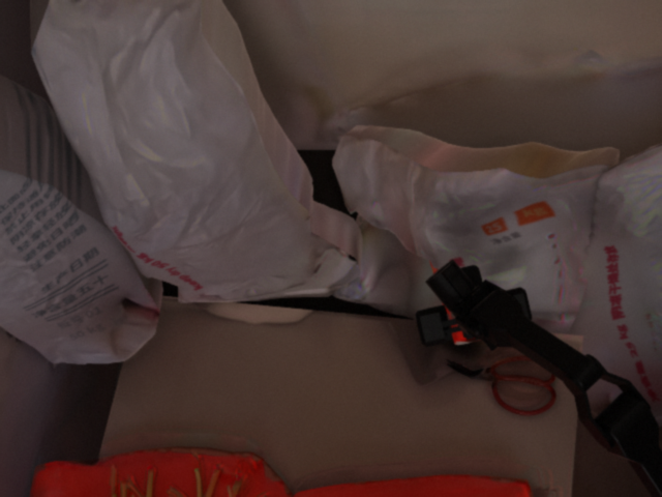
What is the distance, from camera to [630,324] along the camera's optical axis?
218.8 centimetres

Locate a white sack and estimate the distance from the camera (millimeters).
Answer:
[124,87], 1692 millimeters

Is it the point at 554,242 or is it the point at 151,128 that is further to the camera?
the point at 554,242

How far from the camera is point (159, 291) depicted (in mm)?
2067

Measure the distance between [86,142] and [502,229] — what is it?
0.72 meters

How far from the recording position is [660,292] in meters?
2.15

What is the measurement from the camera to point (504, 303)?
179.2 cm

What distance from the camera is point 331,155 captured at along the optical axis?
7.732 ft

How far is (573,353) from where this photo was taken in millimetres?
1697

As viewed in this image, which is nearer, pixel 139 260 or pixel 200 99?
pixel 200 99

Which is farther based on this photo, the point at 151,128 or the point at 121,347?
the point at 121,347

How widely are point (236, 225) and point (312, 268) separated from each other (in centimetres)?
25.8

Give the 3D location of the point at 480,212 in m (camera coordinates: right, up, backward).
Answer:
(0.249, 0.059, -1.986)

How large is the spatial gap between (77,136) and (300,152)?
2.401ft

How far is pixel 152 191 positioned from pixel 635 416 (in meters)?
0.76

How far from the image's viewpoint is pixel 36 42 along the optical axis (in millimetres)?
1670

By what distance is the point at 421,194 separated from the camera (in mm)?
2013

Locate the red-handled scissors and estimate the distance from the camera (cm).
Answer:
[483,375], 204.6 cm

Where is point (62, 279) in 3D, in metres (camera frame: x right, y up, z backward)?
(-0.409, -0.046, -1.819)
